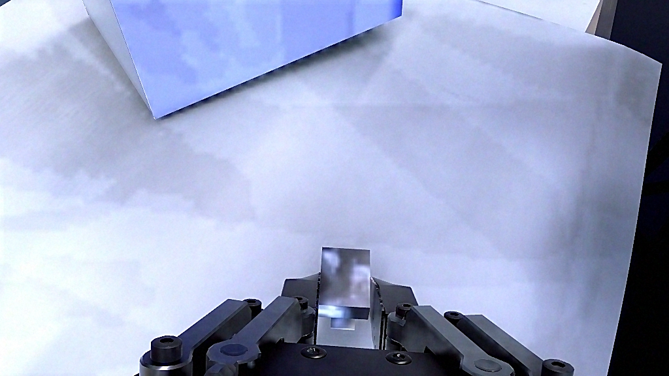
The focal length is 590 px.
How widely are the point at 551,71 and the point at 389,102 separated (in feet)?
0.376

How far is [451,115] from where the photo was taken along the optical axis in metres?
0.351

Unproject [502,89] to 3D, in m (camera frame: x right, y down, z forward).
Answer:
(0.106, -0.062, 0.369)

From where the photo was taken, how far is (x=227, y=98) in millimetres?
351

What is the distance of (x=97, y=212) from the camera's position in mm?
290

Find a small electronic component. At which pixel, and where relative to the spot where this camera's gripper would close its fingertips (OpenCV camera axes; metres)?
(347,277), offset (0.001, -0.002, -0.009)

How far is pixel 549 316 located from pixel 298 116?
174 mm

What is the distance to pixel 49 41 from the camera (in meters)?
0.381

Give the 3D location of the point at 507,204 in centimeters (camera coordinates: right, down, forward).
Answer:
(9.0, 0.9, 30.6)

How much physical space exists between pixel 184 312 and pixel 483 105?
214 mm

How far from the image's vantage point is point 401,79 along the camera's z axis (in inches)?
14.61

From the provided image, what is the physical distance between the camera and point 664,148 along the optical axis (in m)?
1.017

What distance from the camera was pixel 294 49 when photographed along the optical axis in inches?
14.01

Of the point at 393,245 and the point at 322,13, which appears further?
the point at 322,13

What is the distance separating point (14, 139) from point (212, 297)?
155mm

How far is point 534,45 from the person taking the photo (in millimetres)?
403

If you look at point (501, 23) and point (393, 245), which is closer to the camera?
point (393, 245)

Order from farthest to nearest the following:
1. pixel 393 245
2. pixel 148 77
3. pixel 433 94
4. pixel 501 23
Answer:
pixel 501 23, pixel 433 94, pixel 148 77, pixel 393 245
